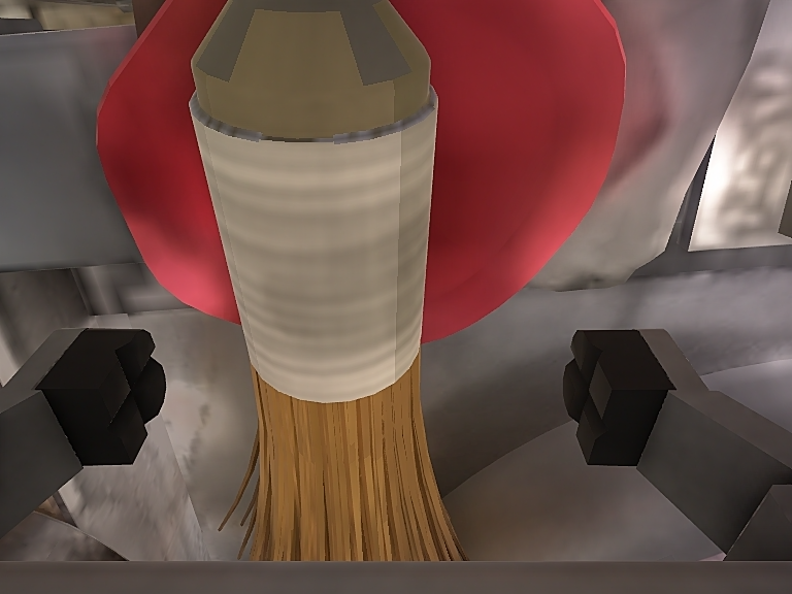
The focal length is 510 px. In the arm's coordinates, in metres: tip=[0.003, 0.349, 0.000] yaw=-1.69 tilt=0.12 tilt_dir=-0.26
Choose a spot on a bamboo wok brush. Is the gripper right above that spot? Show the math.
Bamboo wok brush: pixel (306, 226)
Going straight down, the gripper lands at: (366, 306)
Error right in the image ≈ -0.011 m
Error up in the image ≈ 0.021 m
Image right, in the arm's axes = (cos(yaw), sin(yaw)) = (cos(-1.69), sin(-1.69)) = (-0.119, -0.993)
Image up, in the arm's axes = (-sin(yaw), cos(yaw)) = (0.993, -0.119)
Move = error right × image right + error up × image up = -0.011 × (-0.119, -0.993) + 0.021 × (0.993, -0.119) = (0.022, 0.008) m
New position = tip + move = (0.003, 0.349) + (0.022, 0.008) = (0.025, 0.357) m
Length of the move = √(0.022² + 0.008²) = 0.023 m
Lined up (within 0.02 m)? 0.023 ≥ 0.02, so no
